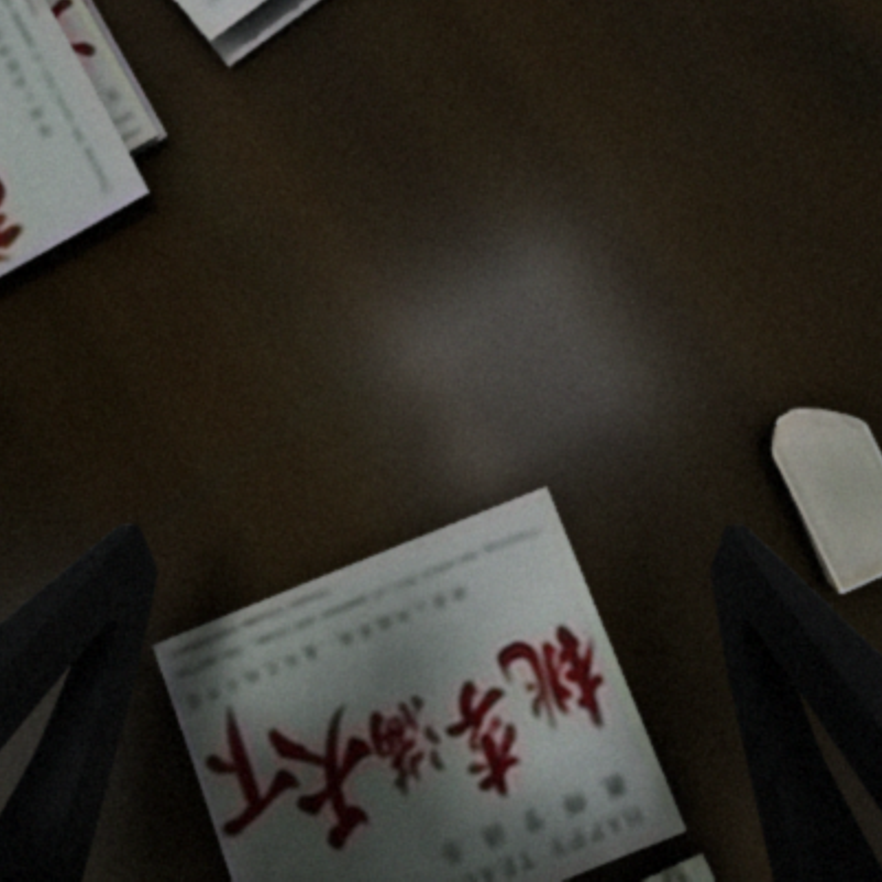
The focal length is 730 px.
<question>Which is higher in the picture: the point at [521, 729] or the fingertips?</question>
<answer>The fingertips.</answer>
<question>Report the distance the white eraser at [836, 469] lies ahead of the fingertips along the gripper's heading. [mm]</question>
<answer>48 mm.</answer>
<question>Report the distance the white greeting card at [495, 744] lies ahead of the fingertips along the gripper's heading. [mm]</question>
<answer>6 mm.</answer>
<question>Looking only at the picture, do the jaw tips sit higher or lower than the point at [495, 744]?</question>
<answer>Higher.</answer>
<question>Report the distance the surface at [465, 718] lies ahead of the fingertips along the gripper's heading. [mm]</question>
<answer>10 mm.</answer>
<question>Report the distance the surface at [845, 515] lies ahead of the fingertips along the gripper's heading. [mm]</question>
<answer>40 mm.</answer>
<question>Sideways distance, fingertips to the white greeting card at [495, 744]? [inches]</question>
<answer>Right: 0.5 in.</answer>
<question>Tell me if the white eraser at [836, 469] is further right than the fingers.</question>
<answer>Yes.</answer>
